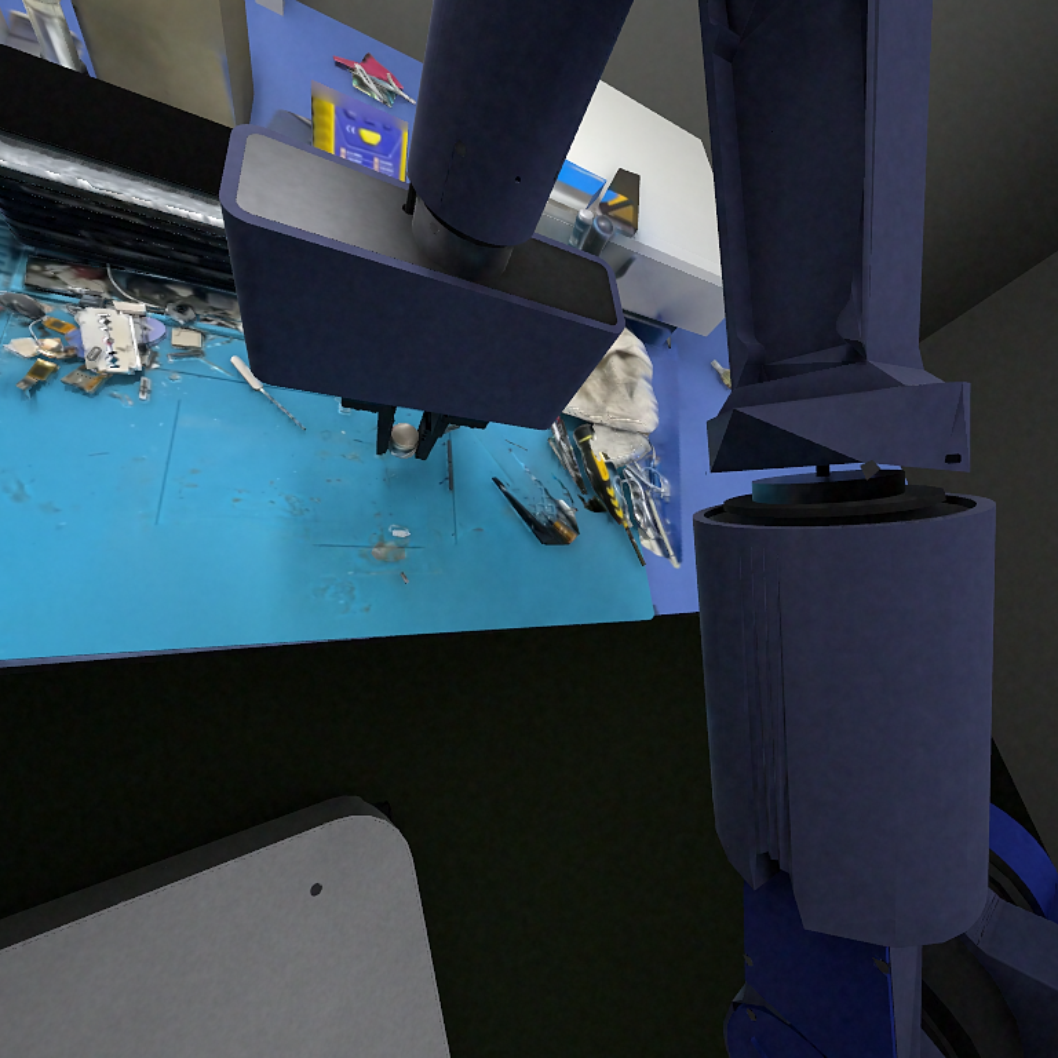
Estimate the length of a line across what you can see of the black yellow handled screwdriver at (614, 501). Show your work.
Actual size ≈ 12.9 cm
Edge pixels: (580, 425), (644, 566)
Size in pixels = sqrt((644 - 580)^2 + (566 - 425)^2) = 155 px
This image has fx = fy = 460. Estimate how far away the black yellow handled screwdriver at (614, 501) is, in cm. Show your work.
Depth = focal length * actual size / size in pixels = 460 * 12.9 / 155 = 38.3 cm
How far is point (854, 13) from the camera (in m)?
0.089
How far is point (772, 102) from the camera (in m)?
0.105
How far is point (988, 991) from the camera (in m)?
0.145
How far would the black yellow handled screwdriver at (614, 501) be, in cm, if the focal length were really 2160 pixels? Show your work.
Depth = focal length * actual size / size in pixels = 2160 * 12.9 / 155 = 179.8 cm
